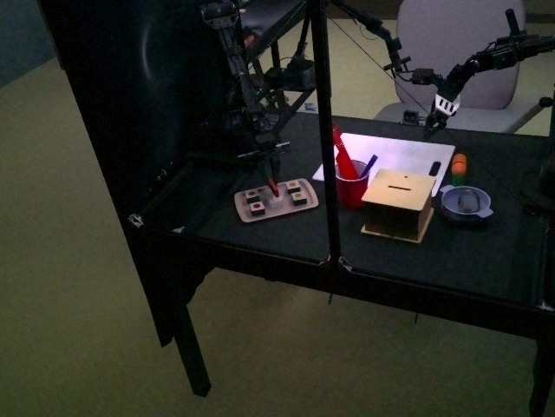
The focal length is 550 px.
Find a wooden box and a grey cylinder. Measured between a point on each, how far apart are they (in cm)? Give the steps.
Wooden box: pixel (399, 204), depth: about 132.1 cm
Grey cylinder: pixel (467, 204), depth: about 143.8 cm
Difference in the image plane: about 20.3 cm
Depth difference = 143.8 - 132.1 = 11.7 cm
Distance = sqrt(difference in the image plane^2 + depth difference^2) = sqrt(20.3^2 + 11.7^2) = 23.4 cm
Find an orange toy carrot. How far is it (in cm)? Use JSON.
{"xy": [456, 169], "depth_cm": 154.3}
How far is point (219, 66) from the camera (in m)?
1.646
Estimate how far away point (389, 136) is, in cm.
179.3
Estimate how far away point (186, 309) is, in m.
1.760
